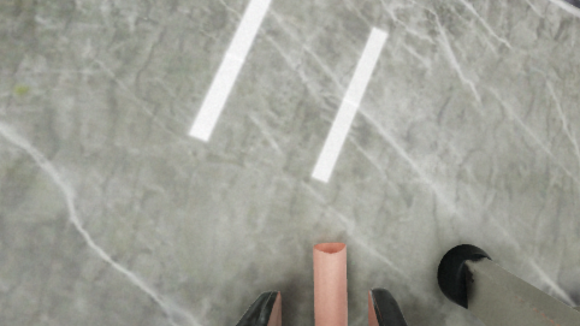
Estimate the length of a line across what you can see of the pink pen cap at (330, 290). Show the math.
Actual span ≈ 1.2 cm
Endpoints: (314, 291), (346, 290)
Span in pixels = √((346 - 314)² + (291 - 290)²) = 32 px
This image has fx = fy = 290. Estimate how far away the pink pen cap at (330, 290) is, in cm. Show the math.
Distance from the camera = focal length × actual span / span in pixels = 290 × 1.2 / 32 = 10.9 cm
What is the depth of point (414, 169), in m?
0.123
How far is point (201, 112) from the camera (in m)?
0.110
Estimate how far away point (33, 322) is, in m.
0.098
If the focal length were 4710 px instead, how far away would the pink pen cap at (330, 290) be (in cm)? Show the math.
Distance from the camera = focal length × actual span / span in pixels = 4710 × 1.2 / 32 = 176.6 cm
